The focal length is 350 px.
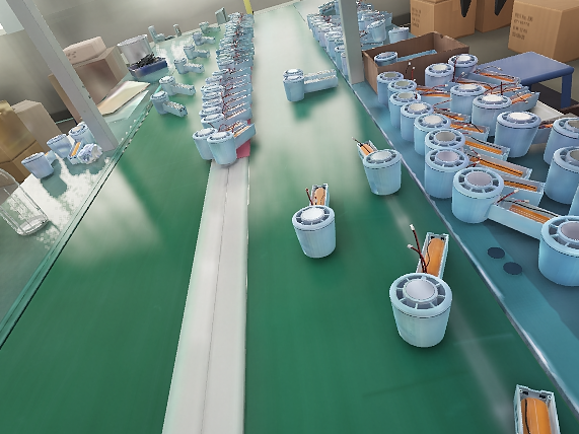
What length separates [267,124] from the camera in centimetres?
92.2

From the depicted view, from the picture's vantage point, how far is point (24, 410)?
430mm

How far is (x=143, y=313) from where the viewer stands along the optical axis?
50.6 cm

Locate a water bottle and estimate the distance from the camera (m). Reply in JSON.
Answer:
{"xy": [25, 214], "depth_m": 0.740}

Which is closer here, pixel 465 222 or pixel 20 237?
pixel 465 222

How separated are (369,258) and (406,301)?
13.4 centimetres

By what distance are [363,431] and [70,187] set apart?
2.971 feet

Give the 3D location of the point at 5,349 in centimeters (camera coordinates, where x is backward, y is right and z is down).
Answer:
(-51.9, -41.7, 19.4)

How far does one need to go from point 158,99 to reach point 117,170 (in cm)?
35.2

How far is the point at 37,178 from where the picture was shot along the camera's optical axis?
1.012 meters

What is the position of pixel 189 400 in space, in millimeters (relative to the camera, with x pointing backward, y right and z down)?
(-384, -109, 199)

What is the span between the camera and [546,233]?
368mm

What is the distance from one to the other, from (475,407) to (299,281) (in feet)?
0.789

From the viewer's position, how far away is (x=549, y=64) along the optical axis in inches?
58.28

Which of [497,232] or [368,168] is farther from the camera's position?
[368,168]

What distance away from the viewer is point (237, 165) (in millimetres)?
774

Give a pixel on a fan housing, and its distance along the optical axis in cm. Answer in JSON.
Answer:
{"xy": [486, 188], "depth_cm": 44.3}

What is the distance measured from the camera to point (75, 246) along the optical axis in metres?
0.688

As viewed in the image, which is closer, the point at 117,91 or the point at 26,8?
the point at 26,8
